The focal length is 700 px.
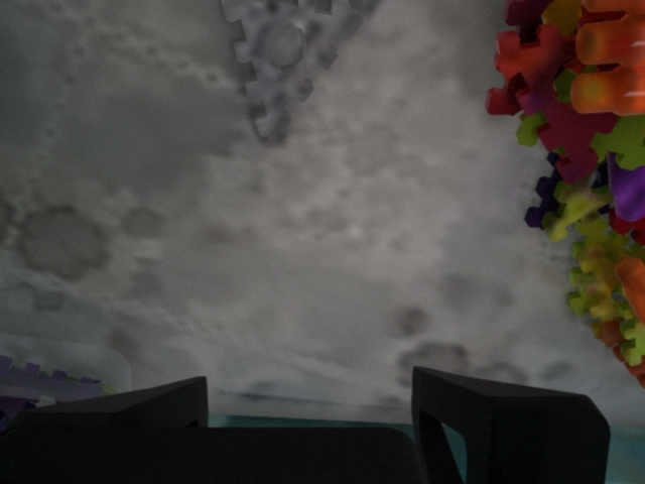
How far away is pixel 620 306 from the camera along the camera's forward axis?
0.327 metres

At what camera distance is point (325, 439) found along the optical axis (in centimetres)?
11.4

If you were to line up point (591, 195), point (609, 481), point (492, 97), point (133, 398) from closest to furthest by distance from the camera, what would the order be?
1. point (133, 398)
2. point (492, 97)
3. point (591, 195)
4. point (609, 481)

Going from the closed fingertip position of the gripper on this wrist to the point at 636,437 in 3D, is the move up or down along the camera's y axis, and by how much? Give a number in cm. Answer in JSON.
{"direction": "down", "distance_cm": 6.9}

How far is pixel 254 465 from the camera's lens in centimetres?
10.9

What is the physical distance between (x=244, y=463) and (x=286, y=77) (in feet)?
0.571

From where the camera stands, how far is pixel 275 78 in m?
0.255

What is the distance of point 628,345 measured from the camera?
336 mm

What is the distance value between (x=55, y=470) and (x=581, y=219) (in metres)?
0.251

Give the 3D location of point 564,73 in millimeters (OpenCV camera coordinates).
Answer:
(79, -55, 226)

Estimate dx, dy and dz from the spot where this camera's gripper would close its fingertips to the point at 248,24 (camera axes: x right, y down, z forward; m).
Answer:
(-0.022, -0.118, 0.047)

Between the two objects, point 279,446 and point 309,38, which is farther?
point 309,38

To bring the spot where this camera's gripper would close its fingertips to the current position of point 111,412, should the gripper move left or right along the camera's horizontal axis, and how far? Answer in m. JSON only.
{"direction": "left", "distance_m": 0.033}

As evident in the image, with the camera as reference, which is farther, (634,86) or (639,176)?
(639,176)

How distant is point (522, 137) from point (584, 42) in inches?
1.60

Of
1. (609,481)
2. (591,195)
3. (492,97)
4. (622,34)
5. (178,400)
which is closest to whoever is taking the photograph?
(178,400)

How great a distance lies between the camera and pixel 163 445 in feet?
0.369

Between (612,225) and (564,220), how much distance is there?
2.4cm

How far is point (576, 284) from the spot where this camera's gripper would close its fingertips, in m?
0.183

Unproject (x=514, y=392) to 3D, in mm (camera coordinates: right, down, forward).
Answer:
(34, 27, 125)

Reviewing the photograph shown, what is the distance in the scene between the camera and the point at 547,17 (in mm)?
226

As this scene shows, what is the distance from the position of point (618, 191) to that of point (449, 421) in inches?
6.51

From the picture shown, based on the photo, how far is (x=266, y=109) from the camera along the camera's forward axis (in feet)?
0.860

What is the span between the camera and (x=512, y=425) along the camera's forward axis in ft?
0.384

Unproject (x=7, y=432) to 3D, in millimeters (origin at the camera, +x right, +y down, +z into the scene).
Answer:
(-52, 32, 116)

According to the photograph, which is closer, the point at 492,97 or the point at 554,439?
the point at 554,439
